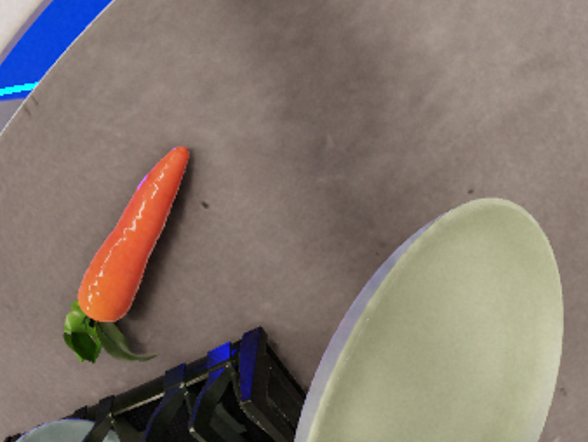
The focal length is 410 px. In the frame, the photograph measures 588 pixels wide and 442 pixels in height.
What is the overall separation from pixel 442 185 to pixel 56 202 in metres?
0.278

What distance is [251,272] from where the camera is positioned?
282 mm

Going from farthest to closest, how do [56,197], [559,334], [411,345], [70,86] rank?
[56,197] → [70,86] → [559,334] → [411,345]

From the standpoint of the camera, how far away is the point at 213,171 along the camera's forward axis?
26.0 cm

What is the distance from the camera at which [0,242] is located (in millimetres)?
284

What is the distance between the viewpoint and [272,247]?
0.904 ft

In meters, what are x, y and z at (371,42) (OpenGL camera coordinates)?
(0.047, 0.110, -0.231)

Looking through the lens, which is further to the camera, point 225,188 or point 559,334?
point 225,188

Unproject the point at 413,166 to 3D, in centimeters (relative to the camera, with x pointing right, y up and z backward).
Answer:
(7.7, 3.6, -25.4)

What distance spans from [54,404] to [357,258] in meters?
0.339

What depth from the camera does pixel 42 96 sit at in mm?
246

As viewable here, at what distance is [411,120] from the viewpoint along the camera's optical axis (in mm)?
245

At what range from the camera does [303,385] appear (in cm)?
31.2

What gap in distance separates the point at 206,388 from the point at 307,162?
6.74 inches

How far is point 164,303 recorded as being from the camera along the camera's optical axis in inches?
11.54

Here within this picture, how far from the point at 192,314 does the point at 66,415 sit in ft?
0.692

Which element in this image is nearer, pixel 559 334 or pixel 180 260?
pixel 559 334
